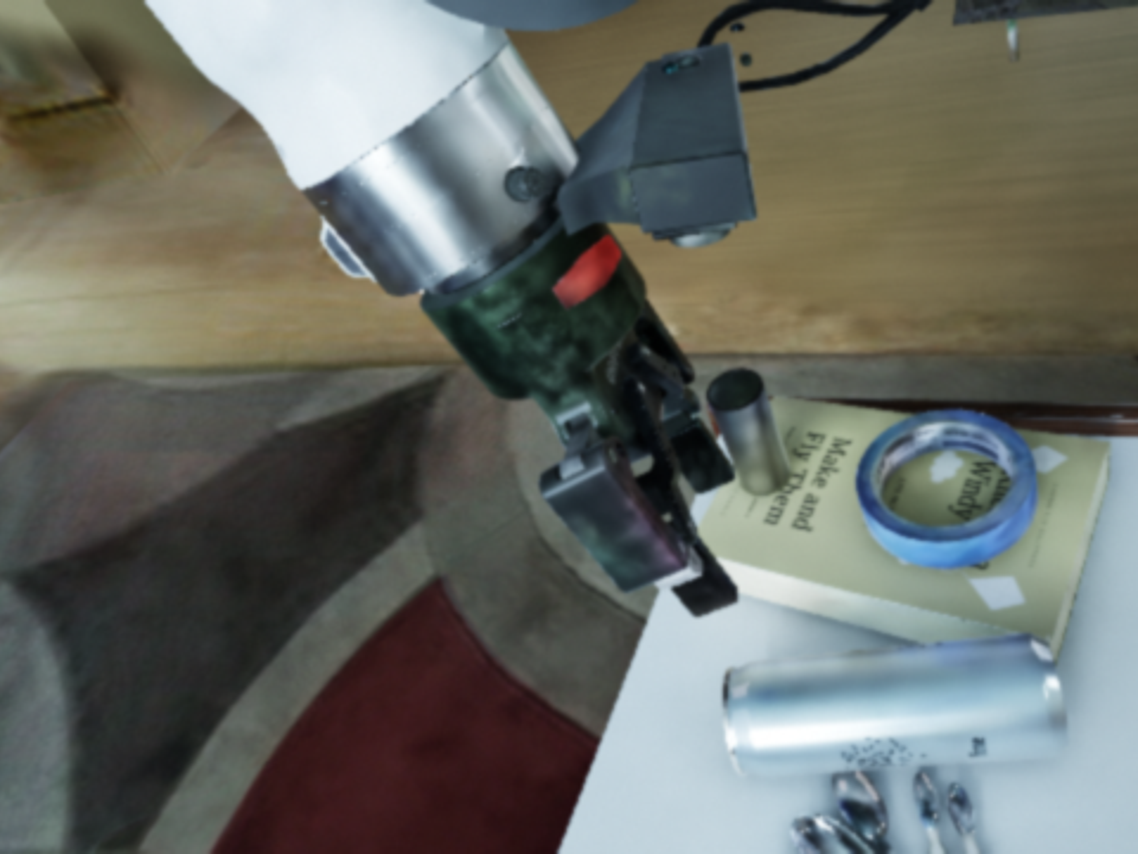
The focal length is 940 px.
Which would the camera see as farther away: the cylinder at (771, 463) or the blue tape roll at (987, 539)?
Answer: Between the cylinder at (771, 463) and the blue tape roll at (987, 539), the one lying at greater depth is the cylinder.
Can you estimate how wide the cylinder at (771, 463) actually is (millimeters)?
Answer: The cylinder at (771, 463) measures 33 millimeters across.
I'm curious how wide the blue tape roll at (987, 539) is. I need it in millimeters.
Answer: The real width of the blue tape roll at (987, 539) is roughly 94 millimeters.
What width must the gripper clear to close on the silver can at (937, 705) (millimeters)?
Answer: The real-world width of the silver can at (937, 705) is close to 55 millimeters.
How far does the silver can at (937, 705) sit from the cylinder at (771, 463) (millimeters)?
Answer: The distance of the cylinder at (771, 463) from the silver can at (937, 705) is about 176 millimeters.
